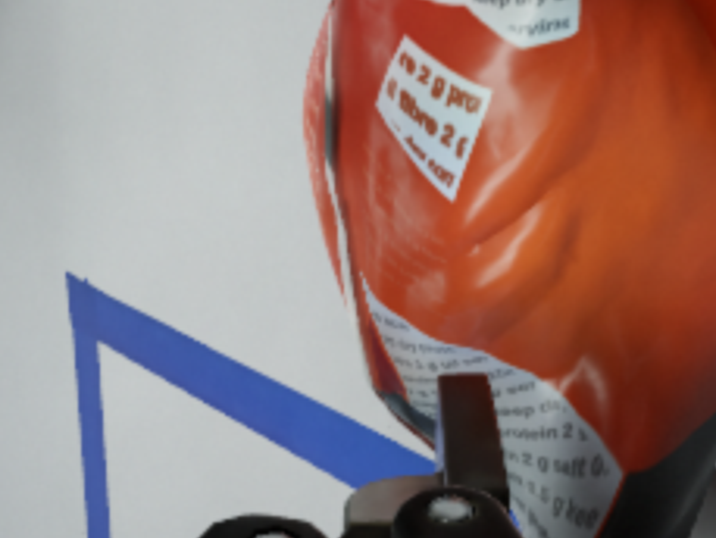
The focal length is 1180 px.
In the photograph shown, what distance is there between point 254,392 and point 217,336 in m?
0.027

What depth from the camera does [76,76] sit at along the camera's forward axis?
18.58 inches

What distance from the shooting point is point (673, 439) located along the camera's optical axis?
198 millimetres

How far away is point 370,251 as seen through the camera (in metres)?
0.213

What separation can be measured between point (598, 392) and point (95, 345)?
338 millimetres

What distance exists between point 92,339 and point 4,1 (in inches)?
5.87

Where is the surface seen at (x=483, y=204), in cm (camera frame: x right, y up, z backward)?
(2.0, 1.0, -18.9)

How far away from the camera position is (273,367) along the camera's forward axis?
39.7 cm

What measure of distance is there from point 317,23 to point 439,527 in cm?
24.8

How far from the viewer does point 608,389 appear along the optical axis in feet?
0.659

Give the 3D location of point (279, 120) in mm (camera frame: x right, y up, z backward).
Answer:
(-24, 46, -369)

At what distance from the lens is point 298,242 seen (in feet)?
1.223

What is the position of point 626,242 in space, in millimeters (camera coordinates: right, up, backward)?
(45, 4, -195)

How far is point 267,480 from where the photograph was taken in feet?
1.355

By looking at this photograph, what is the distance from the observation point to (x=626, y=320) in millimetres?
200

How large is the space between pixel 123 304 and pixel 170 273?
0.044 m

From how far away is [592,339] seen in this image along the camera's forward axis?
20.1cm

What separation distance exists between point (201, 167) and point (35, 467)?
23.9 centimetres
